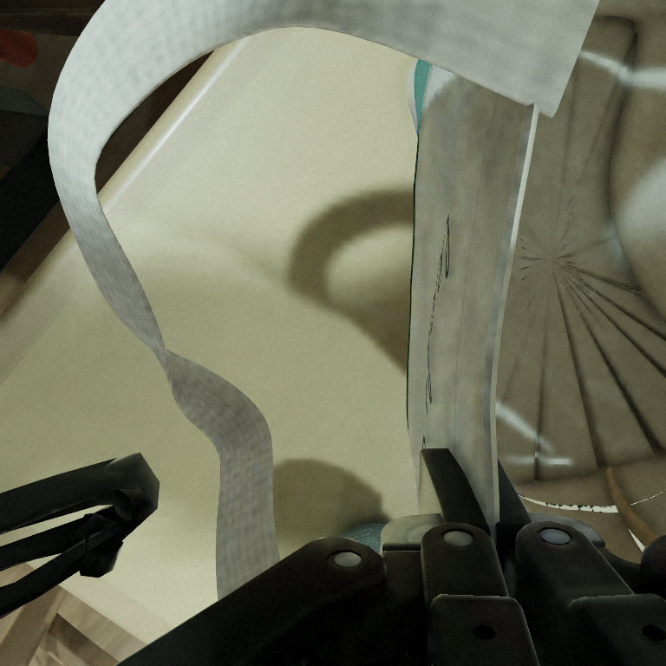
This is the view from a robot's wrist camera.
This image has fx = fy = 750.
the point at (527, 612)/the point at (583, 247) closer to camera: point at (527, 612)
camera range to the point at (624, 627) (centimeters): 9
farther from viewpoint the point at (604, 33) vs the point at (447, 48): point at (604, 33)
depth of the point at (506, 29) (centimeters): 11
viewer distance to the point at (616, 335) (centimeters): 47
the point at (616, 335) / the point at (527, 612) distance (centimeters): 38
